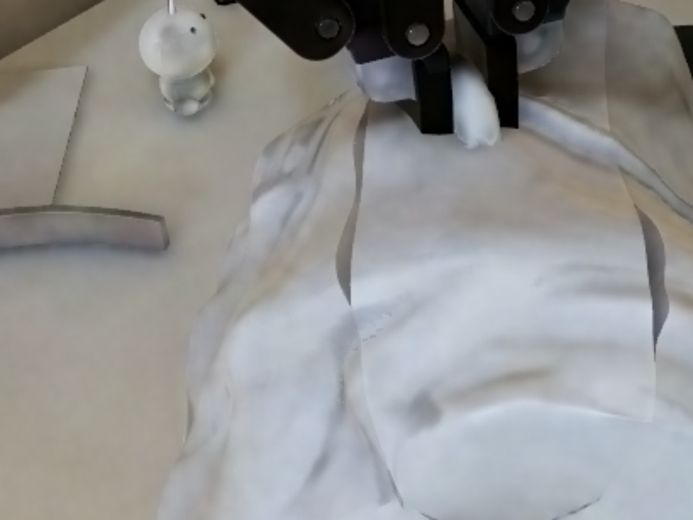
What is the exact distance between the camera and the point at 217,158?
753mm

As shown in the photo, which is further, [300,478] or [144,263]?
[144,263]

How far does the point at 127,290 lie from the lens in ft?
2.20

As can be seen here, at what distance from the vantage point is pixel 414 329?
0.24 meters

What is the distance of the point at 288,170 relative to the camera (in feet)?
1.06

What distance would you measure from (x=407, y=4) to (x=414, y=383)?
7.4cm

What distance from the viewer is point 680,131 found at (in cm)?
31.7

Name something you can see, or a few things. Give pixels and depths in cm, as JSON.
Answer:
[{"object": "small white figurine", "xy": [188, 39], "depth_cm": 75.3}, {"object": "white cloth", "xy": [458, 285], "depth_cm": 23.8}]

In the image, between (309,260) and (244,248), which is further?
(244,248)

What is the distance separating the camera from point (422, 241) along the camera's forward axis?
0.24 m

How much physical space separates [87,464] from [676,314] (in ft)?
1.33

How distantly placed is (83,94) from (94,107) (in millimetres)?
18

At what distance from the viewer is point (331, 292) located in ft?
0.81

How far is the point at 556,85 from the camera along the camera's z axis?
0.981 ft

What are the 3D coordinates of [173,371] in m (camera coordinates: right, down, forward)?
(-0.085, 0.055, 0.624)

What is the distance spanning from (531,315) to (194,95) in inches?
22.56

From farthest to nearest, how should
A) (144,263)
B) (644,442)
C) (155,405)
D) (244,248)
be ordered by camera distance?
(144,263) > (155,405) > (244,248) > (644,442)

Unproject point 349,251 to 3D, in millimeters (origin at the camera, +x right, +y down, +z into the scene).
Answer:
(1, -2, 258)
